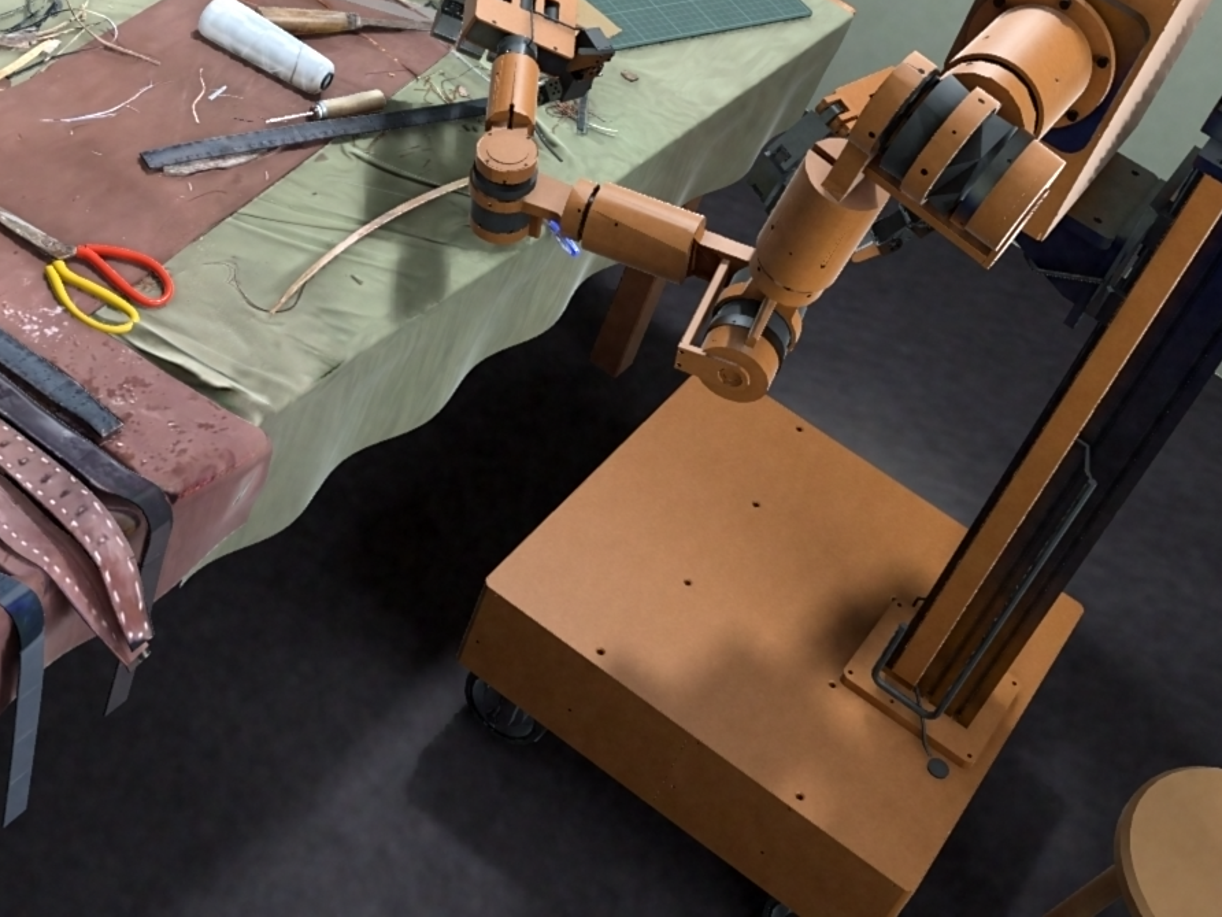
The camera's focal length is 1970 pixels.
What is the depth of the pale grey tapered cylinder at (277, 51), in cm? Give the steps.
Physical span ≈ 16.5 cm
Edges: (204, 9), (331, 82)
Span in pixels = √((331 − 204)² + (82 − 9)²) = 146 px
Depth = focal length × physical span / span in pixels = 1970 × 16.5 / 146 = 222.6 cm
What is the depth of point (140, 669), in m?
2.538
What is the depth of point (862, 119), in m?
1.629
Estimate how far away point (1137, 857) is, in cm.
217.2
